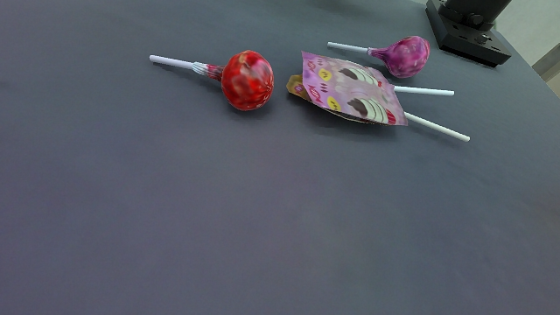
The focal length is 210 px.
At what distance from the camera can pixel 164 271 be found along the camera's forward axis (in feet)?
0.21

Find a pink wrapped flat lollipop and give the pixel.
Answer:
(364, 83)

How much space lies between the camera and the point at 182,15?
0.17 meters

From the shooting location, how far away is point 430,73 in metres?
0.19

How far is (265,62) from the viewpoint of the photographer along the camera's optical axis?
99mm

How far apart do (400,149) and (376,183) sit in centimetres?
3.4

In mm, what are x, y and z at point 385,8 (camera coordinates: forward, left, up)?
(310, -157, 222)

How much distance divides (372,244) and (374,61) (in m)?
0.17

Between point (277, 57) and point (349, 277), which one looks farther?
point (277, 57)

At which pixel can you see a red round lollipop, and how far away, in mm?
[242, 87], 94 mm

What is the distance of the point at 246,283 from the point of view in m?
0.07

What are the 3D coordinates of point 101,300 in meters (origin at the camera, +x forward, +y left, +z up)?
(0.057, 0.048, -0.039)

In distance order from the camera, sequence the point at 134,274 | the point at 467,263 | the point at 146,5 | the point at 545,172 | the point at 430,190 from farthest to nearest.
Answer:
1. the point at 146,5
2. the point at 545,172
3. the point at 430,190
4. the point at 467,263
5. the point at 134,274

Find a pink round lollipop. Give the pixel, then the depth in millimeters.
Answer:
(401, 61), 155 millimeters

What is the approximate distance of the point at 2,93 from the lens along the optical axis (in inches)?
3.60

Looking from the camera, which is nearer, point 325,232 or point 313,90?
point 325,232

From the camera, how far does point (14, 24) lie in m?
0.12

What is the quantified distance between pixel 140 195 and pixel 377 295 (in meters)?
0.09

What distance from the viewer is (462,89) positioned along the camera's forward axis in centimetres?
18.4

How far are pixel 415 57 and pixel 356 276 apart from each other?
0.507 ft
